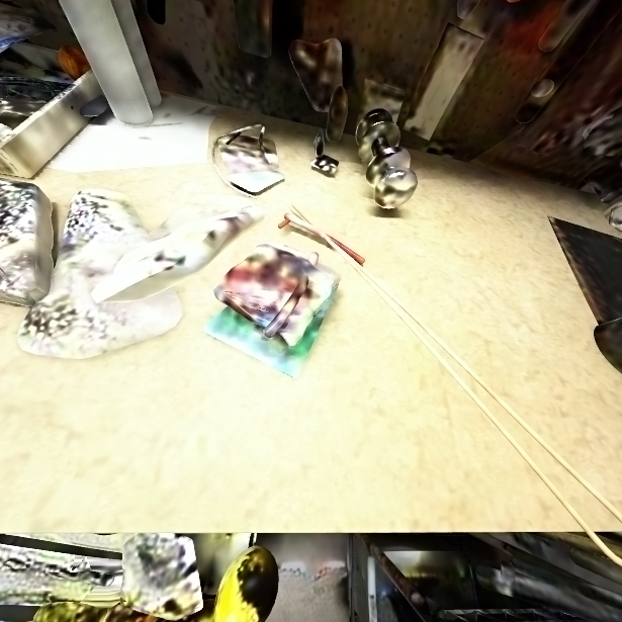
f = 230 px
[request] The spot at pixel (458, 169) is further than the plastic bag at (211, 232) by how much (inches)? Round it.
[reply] 10 in.
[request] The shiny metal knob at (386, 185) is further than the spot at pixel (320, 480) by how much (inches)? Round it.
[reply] 5 in.
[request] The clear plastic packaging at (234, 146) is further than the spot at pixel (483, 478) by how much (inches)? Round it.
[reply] 6 in.
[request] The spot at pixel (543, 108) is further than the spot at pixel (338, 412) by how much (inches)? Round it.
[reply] 7 in.
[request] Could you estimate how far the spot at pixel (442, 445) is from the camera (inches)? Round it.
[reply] 8 in.
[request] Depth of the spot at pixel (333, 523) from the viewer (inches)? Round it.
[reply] 7 in.
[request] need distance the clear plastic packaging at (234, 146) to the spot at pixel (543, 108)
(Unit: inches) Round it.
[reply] 21 in.
